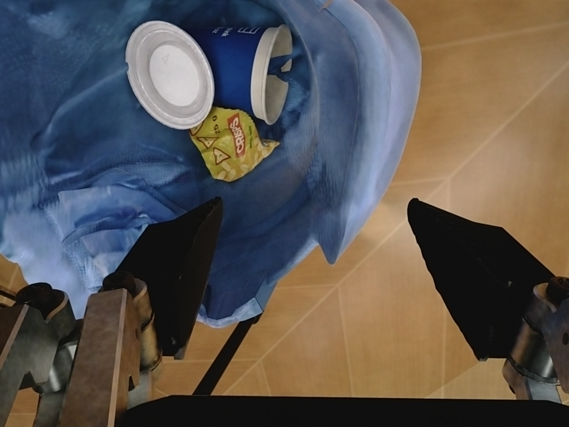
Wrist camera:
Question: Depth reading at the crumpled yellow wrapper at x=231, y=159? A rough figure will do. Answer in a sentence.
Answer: The crumpled yellow wrapper at x=231, y=159 has a depth from the camera of 36 centimeters.

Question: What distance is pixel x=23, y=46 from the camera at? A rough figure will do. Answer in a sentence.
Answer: The depth of pixel x=23, y=46 is 23 centimeters.

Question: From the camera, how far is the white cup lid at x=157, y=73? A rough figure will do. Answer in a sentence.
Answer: Seen from the camera, the white cup lid at x=157, y=73 lies at a depth of 33 centimeters.

